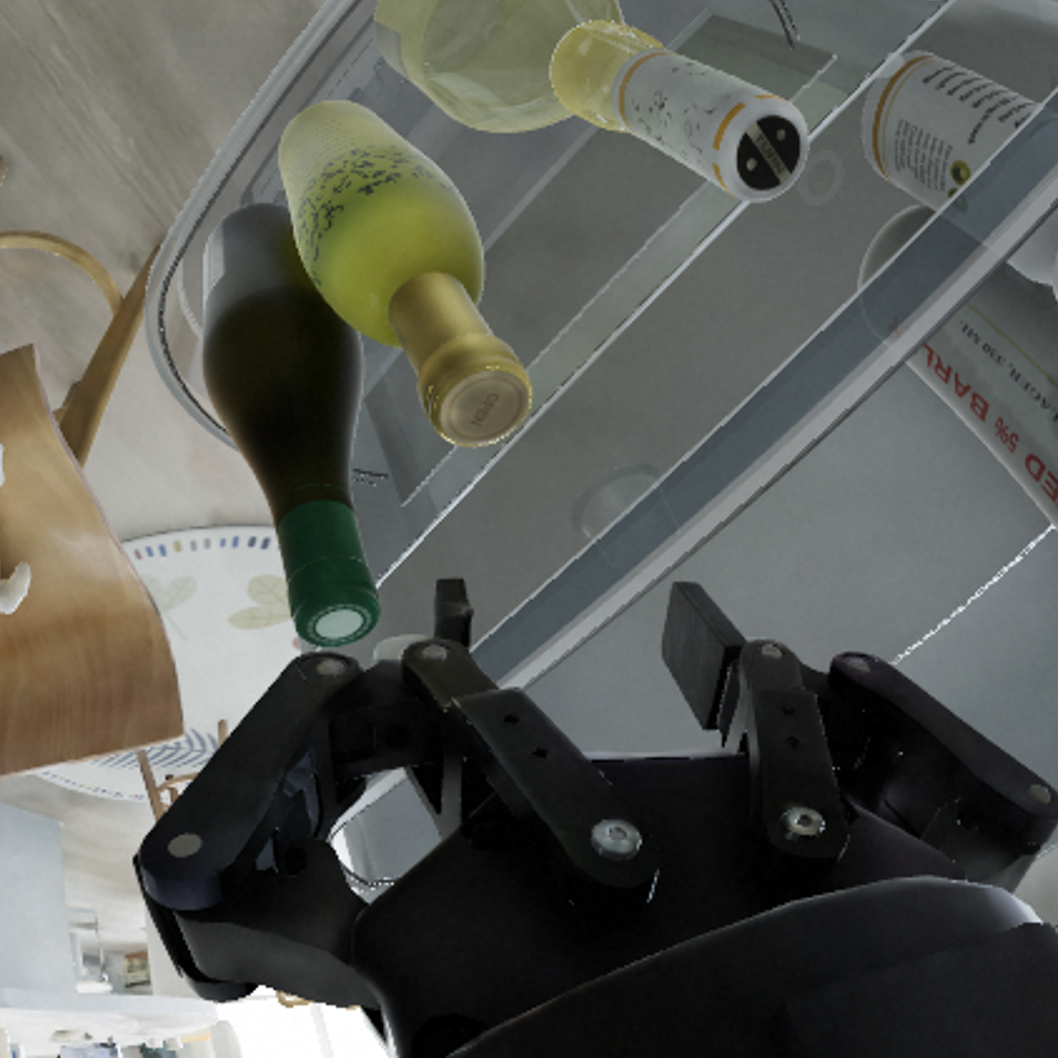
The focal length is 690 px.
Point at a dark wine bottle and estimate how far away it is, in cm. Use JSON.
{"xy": [277, 374], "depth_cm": 24.9}
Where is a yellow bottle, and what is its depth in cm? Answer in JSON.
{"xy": [402, 256], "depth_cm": 20.3}
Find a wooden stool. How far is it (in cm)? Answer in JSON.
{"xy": [16, 698], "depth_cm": 66.2}
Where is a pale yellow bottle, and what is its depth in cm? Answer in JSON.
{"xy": [487, 56], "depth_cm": 19.0}
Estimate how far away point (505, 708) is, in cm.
9.9
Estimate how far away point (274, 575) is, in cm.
158.8
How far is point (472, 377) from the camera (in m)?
0.172
